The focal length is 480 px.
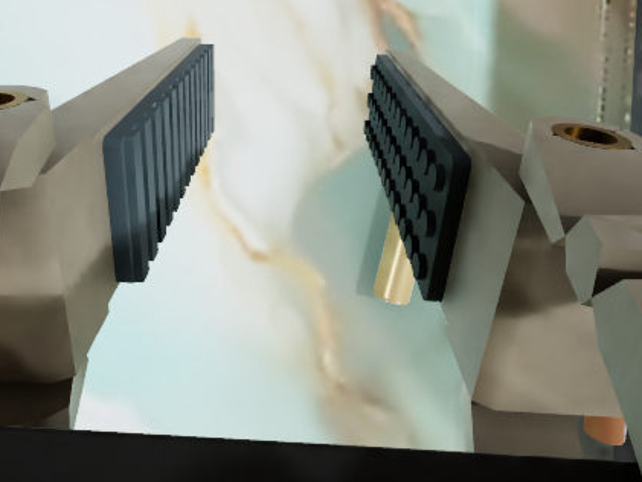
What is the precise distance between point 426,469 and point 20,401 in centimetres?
4.2

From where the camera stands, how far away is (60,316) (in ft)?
0.147

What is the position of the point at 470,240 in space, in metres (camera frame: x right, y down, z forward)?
(0.015, -0.002, 0.052)

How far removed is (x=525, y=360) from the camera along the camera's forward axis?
0.049m

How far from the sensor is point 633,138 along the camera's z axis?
0.042 meters

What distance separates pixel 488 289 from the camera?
0.048m

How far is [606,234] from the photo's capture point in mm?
28

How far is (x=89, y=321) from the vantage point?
5.1cm

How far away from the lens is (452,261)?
0.057 metres

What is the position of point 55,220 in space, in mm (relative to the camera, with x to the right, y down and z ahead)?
(-23, -3, 40)

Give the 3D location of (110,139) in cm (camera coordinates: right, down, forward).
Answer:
(-2.3, -1.2, 4.7)

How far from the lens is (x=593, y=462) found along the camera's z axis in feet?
0.073

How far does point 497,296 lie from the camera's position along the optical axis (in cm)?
4.6
